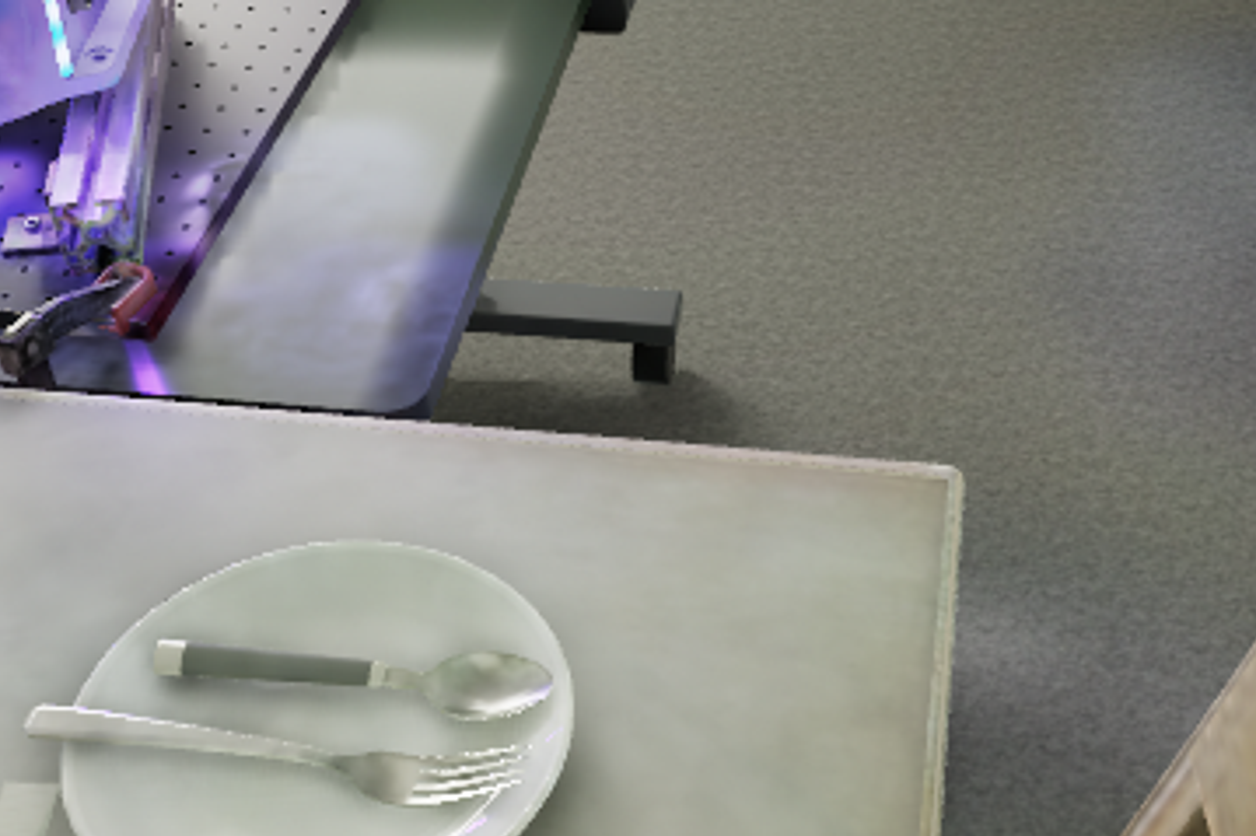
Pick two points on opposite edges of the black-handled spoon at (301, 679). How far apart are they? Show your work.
Physical span ≈ 16.2 cm
Edges: (154, 674), (552, 688)
Span in pixels = √((552 − 154)² + (688 − 674)²) = 398 px
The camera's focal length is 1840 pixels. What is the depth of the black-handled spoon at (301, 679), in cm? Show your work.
Distance = focal length × physical span ÷ span in pixels = 1840 × 16.2 ÷ 398 = 74.9 cm
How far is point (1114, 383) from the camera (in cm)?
205.4
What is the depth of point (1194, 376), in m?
2.06
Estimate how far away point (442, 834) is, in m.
0.68
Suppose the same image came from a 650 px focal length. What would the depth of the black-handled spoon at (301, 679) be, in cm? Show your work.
Distance = focal length × physical span ÷ span in pixels = 650 × 16.2 ÷ 398 = 26.5 cm
